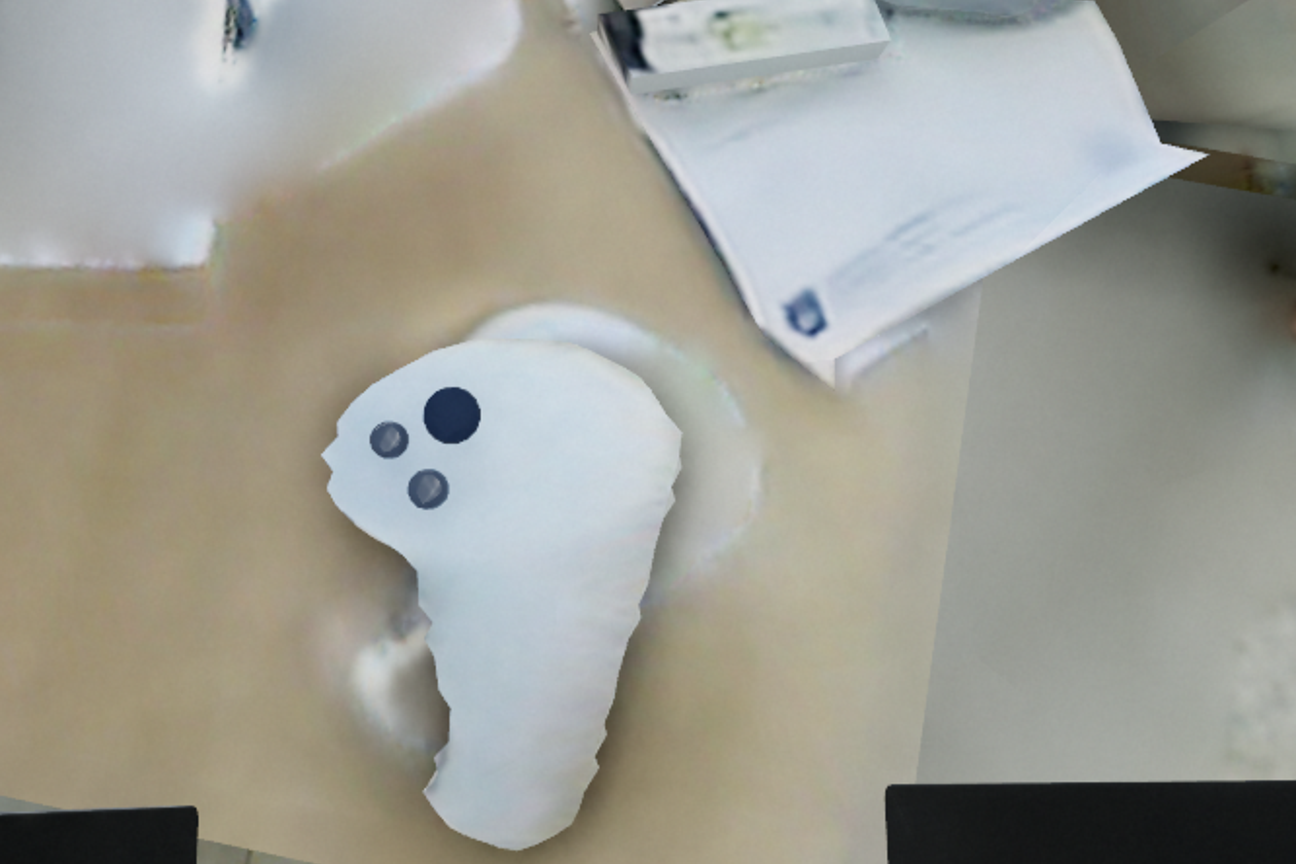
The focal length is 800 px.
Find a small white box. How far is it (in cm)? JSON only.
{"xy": [695, 45], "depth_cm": 23.5}
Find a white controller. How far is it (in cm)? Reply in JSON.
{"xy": [491, 520], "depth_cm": 20.6}
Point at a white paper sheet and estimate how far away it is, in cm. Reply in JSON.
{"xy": [999, 178], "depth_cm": 23.9}
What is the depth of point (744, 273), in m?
0.238
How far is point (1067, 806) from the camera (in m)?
0.069
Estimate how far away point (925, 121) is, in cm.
23.9
